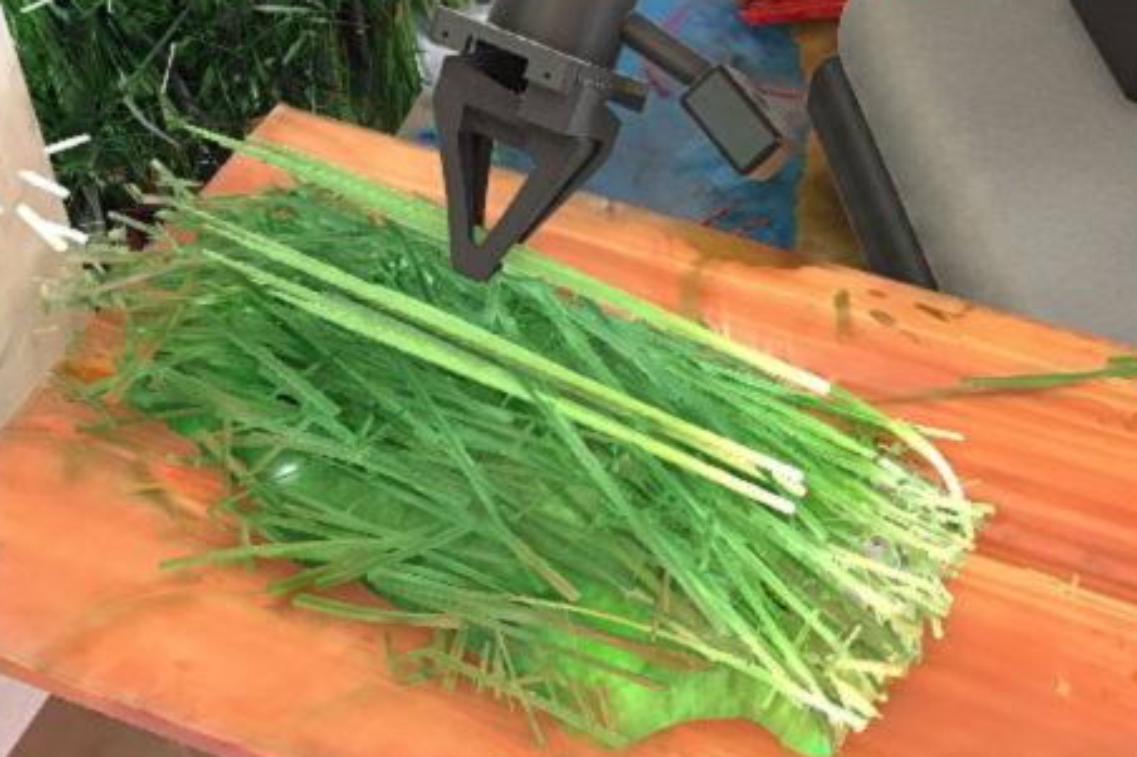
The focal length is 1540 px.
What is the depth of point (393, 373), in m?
0.707
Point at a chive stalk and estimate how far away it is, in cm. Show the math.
Pixel: (630, 303)
Edge pixels: (508, 252), (829, 384)
Span in the image = √((829 − 508)² + (384 − 252)²) = 347 px
Physical span ≈ 14.7 cm
Distance from the camera = focal length × physical span / span in the image = 1540 × 14.7 / 347 = 65.2 cm
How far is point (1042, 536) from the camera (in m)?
0.729
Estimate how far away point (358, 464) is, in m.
0.686
